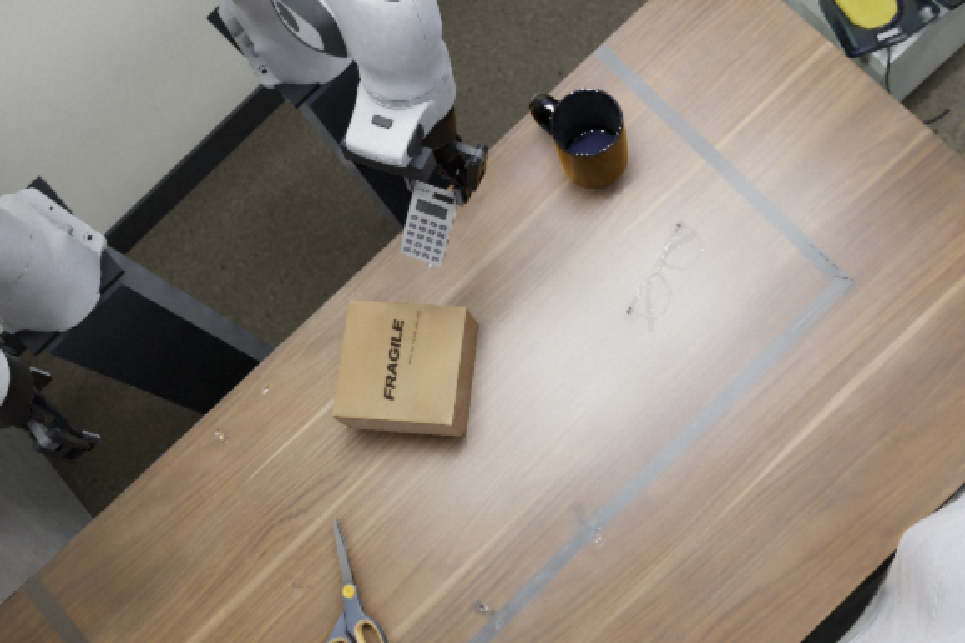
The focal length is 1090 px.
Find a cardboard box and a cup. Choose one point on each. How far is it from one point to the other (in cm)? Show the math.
Cardboard box: pixel (391, 384), depth: about 133.2 cm
Cup: pixel (588, 146), depth: about 144.2 cm
Offset in the image plane: about 40.3 cm
Depth offset = 144.2 - 133.2 = 11.0 cm
Total distance = sqrt(offset in the image plane^2 + depth offset^2) = sqrt(40.3^2 + 11.0^2) = 41.8 cm
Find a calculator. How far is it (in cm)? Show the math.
Position in the image: (433, 239)
Opposite edges: (420, 260), (438, 187)
Size in pixels = sqrt((438 - 420)^2 + (260 - 187)^2) = 75 px
True size: about 8.7 cm
Distance = focal length * true size / size in pixels = 1090 * 8.7 / 75 = 126.4 cm
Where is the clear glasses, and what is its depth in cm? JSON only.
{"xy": [643, 306], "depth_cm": 137.0}
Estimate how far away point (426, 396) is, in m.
1.324
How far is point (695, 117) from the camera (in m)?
1.434
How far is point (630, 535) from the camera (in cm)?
134.5
